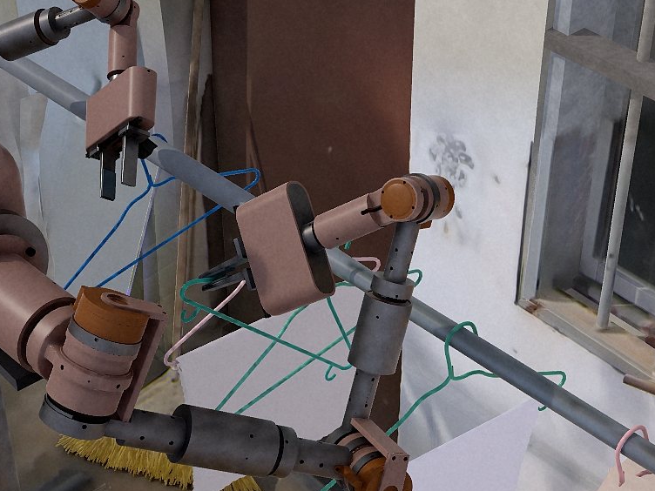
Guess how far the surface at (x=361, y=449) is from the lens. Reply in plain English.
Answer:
It's roughly 1.60 m from the lens.
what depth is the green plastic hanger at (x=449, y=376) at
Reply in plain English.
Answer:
It's 1.81 m away.
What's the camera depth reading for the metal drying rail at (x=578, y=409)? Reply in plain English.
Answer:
Its depth is about 1.65 m.
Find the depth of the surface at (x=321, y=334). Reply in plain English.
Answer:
2.15 m from the camera.
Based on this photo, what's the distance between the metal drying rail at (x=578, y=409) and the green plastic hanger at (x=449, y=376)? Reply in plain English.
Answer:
Approximately 0.21 m.
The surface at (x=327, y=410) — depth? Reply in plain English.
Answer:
Estimated at 2.24 m.
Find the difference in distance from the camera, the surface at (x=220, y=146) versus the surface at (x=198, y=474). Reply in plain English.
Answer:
Roughly 1.31 m.
